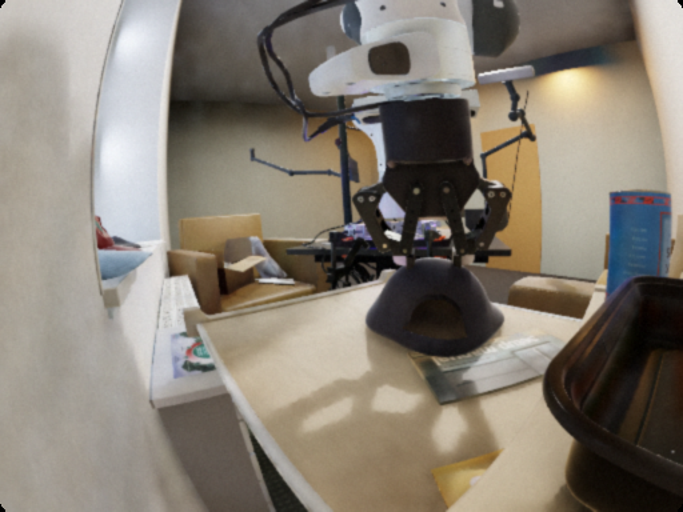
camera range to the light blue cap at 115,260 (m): 0.25
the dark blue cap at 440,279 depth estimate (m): 0.24
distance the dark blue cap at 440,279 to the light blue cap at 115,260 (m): 0.33
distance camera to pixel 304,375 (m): 0.23
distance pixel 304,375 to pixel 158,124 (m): 1.56
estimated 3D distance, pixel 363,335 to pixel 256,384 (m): 0.13
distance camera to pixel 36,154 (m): 0.08
